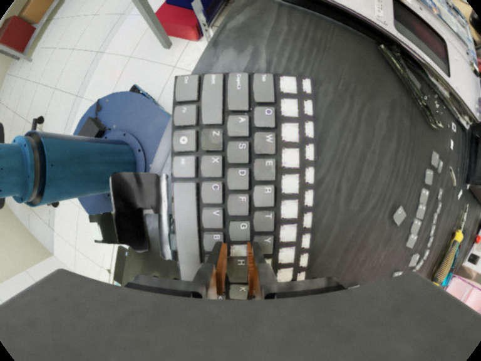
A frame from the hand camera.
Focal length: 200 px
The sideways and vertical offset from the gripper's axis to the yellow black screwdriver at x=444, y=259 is 0.26 m to the right and 0.05 m down.
